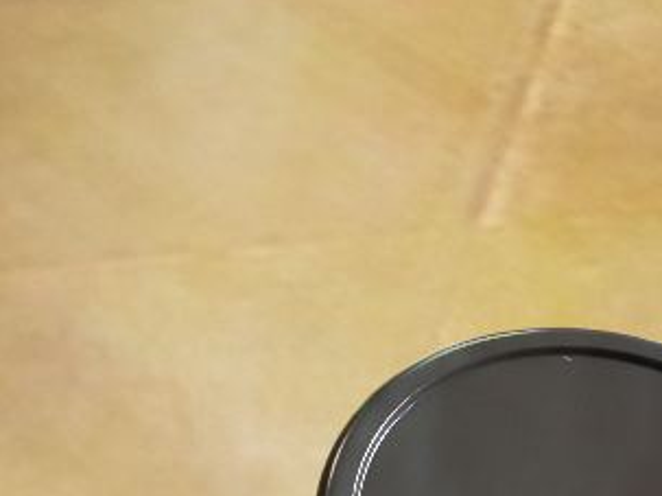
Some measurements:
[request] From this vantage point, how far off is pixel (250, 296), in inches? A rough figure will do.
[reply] 12 in
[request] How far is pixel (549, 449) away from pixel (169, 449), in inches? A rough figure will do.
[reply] 6 in
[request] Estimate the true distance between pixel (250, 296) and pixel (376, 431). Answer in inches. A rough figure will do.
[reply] 6 in
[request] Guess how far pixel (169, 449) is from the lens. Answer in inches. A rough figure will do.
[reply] 11 in
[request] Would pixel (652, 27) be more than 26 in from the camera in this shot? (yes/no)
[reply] No
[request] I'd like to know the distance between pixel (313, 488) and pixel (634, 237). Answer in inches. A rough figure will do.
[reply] 3 in
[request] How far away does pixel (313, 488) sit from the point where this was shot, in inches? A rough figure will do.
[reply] 11 in
